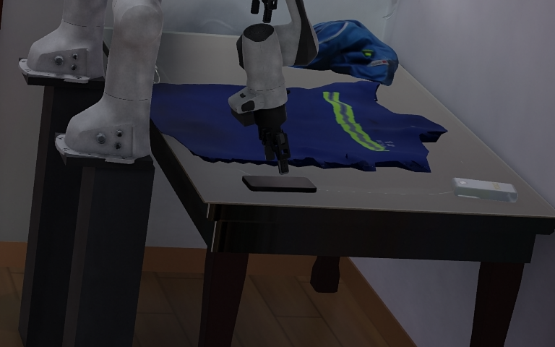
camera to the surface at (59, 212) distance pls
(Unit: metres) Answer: 5.16 m
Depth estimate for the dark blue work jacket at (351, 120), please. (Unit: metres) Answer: 5.05 m
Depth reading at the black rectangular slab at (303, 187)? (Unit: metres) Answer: 4.50 m
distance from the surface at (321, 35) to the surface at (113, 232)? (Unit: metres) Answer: 1.22 m
